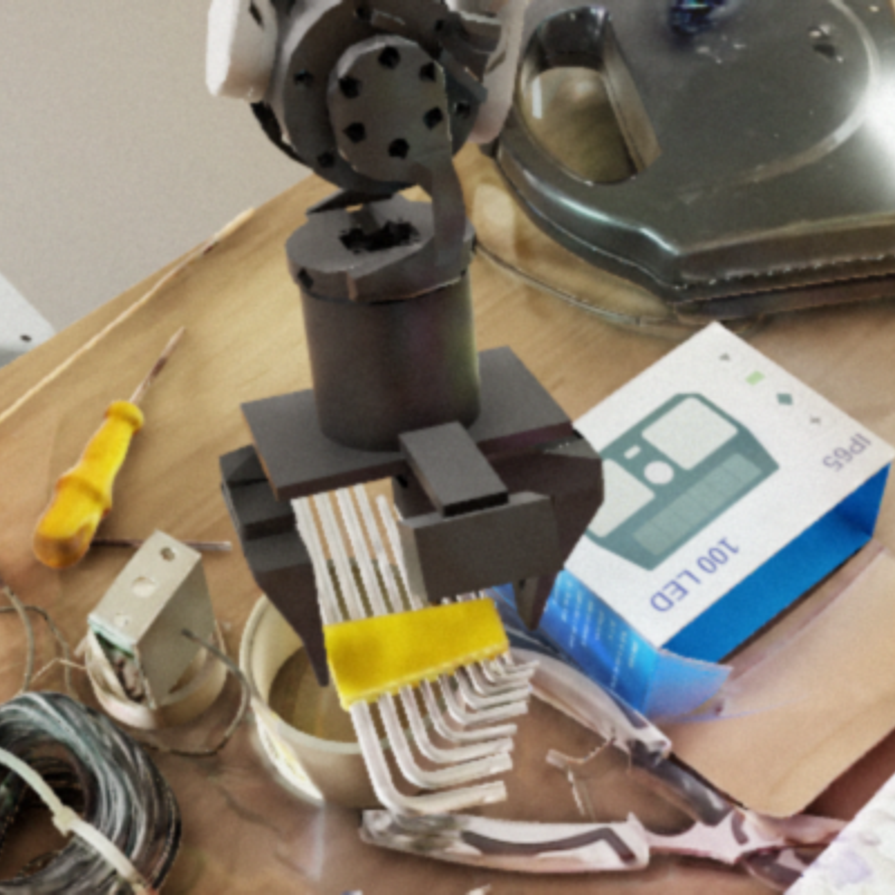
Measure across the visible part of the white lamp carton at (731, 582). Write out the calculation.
Actual size: about 15.0 cm
Edge pixels: (619, 695), (878, 436)
Size in pixels = sqrt((878 - 619)^2 + (695 - 436)^2) = 366 px
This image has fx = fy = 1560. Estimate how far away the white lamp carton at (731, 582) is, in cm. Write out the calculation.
Depth = focal length * actual size / size in pixels = 1560 * 15.0 / 366 = 63.9 cm
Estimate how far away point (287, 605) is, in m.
0.531
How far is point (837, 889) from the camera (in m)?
0.449
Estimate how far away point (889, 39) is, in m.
0.756
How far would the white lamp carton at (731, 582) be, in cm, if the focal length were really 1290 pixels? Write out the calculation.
Depth = focal length * actual size / size in pixels = 1290 * 15.0 / 366 = 52.9 cm
